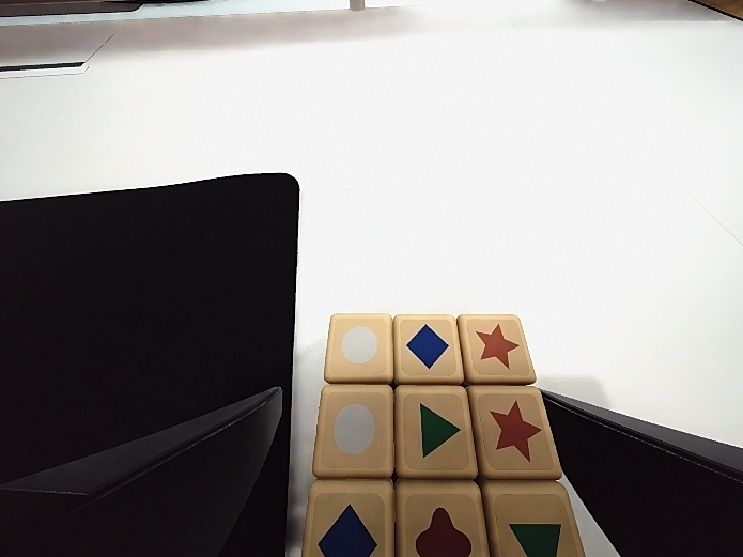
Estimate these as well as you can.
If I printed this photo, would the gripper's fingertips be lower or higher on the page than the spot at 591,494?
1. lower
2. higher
2. higher

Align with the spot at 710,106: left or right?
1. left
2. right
2. right

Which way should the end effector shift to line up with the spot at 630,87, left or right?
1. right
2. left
1. right

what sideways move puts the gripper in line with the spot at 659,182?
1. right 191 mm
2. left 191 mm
1. right 191 mm

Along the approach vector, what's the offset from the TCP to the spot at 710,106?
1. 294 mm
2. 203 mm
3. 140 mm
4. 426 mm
3. 140 mm

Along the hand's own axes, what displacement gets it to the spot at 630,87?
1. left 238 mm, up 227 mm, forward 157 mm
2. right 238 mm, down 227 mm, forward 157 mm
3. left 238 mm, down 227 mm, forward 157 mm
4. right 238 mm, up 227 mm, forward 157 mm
4. right 238 mm, up 227 mm, forward 157 mm

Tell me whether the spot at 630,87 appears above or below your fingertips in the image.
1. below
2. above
2. above

